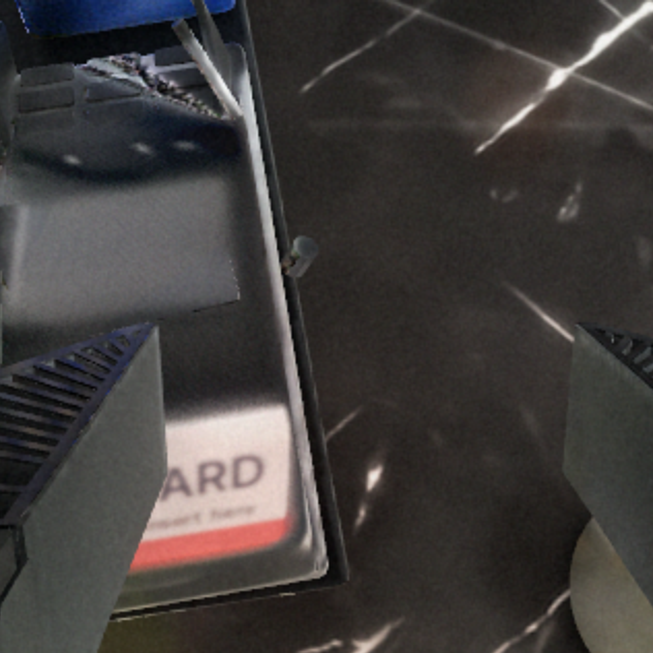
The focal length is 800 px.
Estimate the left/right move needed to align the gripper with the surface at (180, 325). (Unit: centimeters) 3.9 centimetres to the left.
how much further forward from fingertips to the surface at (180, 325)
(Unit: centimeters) 4.6 centimetres.
